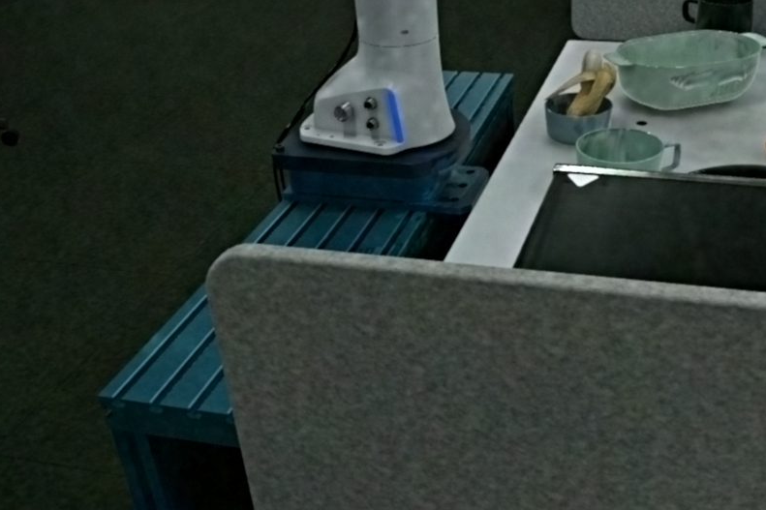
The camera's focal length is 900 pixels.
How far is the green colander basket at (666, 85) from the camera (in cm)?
155.3
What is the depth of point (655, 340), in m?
0.536
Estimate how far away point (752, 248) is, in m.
0.784
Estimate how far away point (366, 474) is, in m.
0.650
